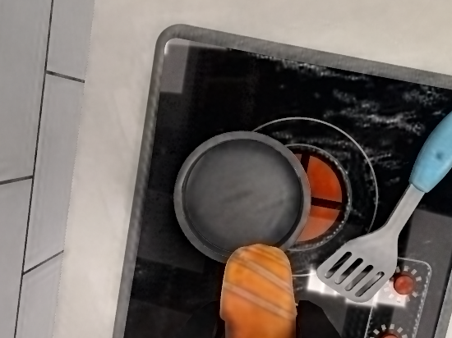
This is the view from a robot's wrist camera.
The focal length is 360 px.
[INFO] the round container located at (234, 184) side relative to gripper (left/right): Left
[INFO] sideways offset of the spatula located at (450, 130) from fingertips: Right: 10.0 cm
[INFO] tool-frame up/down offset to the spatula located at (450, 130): Up: 8.5 cm
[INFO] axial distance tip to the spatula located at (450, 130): 4.7 cm
